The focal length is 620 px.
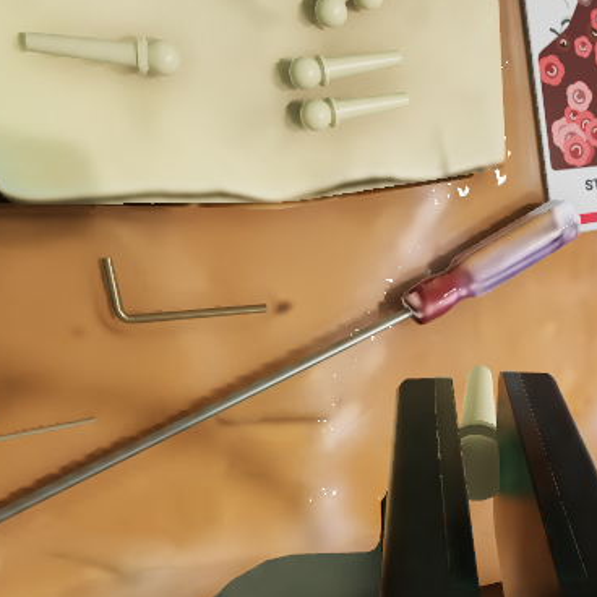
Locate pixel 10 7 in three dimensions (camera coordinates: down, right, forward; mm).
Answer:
(-59, -56, 145)

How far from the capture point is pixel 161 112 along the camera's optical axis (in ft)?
0.503

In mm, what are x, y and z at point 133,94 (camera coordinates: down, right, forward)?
(-45, -35, 152)

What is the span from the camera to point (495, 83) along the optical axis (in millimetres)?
171

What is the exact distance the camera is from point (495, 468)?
0.216 feet

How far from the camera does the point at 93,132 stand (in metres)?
0.151

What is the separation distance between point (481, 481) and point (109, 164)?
118mm

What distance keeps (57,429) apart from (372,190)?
10.1 cm

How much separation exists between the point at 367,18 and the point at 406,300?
75 millimetres

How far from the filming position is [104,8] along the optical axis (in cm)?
14.8

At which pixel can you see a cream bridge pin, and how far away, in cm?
(323, 72), 15.3 cm

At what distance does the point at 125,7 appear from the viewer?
149 mm

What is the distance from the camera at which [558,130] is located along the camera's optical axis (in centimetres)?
18.4

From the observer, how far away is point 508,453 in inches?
2.30

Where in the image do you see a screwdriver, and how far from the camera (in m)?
[532,234], 0.175 m
